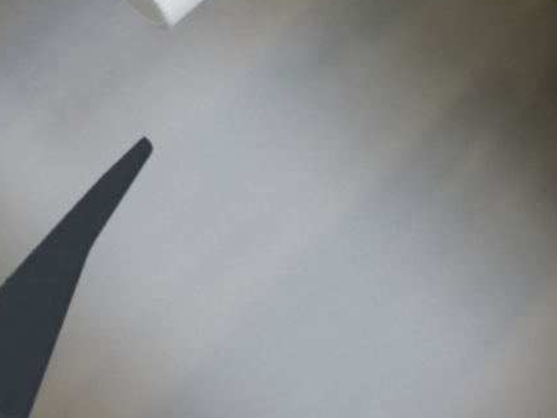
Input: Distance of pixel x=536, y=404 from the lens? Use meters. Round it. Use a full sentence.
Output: The depth at pixel x=536, y=404 is 0.53 metres.
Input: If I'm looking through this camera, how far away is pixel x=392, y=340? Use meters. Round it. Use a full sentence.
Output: From where the picture was taken, pixel x=392, y=340 is about 0.52 metres away.
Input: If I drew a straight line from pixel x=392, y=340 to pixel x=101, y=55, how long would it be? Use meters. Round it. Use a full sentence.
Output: Between pixel x=392, y=340 and pixel x=101, y=55, the distance is 0.15 metres.
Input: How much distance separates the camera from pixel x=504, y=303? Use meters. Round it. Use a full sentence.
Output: Relative to the camera, pixel x=504, y=303 sits at a depth of 0.53 metres.
